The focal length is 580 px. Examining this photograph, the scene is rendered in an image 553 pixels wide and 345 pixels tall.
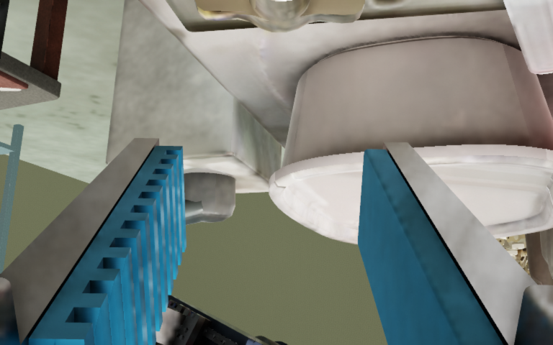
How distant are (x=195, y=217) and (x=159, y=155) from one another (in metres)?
0.265

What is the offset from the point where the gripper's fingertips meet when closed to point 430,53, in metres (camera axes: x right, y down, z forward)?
(0.063, -0.051, 0.147)

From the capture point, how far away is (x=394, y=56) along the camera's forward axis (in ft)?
0.787

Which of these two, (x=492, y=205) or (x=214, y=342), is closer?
(x=492, y=205)

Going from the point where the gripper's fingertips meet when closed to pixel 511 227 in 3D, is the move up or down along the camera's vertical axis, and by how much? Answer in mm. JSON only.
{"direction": "down", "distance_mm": 31}

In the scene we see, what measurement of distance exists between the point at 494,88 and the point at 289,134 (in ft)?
0.297

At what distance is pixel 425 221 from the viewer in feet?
0.199

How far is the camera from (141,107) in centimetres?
33.5

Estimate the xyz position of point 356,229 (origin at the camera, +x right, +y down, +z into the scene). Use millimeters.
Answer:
(54, 39, 398)

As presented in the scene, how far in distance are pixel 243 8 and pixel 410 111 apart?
113mm

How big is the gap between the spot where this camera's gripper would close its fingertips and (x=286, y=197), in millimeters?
200

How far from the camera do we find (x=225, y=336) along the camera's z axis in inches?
17.27

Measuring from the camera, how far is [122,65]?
13.72 inches

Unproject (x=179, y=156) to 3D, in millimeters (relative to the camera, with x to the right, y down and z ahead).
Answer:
(-14, -2, 82)

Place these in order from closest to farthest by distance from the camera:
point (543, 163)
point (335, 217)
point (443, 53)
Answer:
point (543, 163) < point (443, 53) < point (335, 217)

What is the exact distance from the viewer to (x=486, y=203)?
32.2 cm

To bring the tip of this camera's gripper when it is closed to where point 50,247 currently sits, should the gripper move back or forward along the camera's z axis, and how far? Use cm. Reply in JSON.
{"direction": "back", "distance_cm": 3.6}

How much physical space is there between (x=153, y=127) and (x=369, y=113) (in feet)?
0.469

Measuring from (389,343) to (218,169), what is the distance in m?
0.275

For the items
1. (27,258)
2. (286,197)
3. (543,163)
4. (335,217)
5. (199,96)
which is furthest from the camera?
(335,217)

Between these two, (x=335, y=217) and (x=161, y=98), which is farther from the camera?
(x=335, y=217)

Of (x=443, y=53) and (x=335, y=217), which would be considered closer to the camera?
(x=443, y=53)

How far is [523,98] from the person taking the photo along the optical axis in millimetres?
230

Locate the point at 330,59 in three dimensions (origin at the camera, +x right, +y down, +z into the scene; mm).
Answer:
(23, -50, 255)

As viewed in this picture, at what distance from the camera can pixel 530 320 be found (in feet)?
0.121

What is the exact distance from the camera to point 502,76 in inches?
9.09
